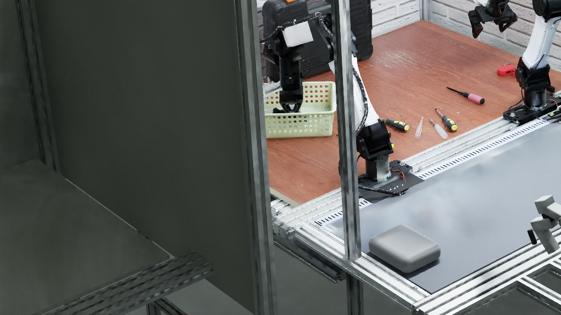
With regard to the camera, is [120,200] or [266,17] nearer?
[120,200]

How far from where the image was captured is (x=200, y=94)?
3019mm

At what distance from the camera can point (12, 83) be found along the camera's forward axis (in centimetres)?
369.0

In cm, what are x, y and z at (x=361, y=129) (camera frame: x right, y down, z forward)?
(21.3, -7.3, 348.9)

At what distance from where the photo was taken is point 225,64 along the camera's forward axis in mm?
2886

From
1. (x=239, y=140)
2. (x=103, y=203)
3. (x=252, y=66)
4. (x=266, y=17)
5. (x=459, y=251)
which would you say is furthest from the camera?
(x=266, y=17)

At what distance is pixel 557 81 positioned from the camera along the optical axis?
4.046m

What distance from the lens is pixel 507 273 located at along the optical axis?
3.127 metres

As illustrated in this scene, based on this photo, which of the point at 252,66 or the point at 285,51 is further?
the point at 285,51

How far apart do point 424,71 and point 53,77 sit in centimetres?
119.6

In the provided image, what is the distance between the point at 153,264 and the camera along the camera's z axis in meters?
3.271

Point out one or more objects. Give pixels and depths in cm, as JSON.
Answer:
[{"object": "light green bin", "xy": [279, 128], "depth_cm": 379.6}]

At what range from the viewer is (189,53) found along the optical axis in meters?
2.996

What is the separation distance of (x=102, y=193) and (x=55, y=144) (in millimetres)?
252

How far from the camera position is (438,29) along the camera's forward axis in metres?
4.459

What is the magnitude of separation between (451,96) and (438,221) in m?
0.745

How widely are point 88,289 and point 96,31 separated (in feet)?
2.159

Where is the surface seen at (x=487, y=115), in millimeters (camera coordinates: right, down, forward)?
(606, -123, 3873)
